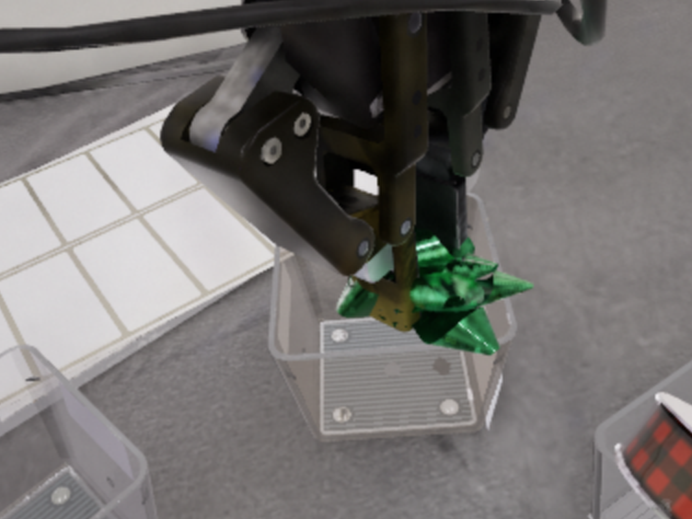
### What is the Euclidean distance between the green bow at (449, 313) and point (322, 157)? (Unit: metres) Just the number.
0.069

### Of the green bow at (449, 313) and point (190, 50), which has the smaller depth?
green bow at (449, 313)

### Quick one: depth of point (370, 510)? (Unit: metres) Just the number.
0.320

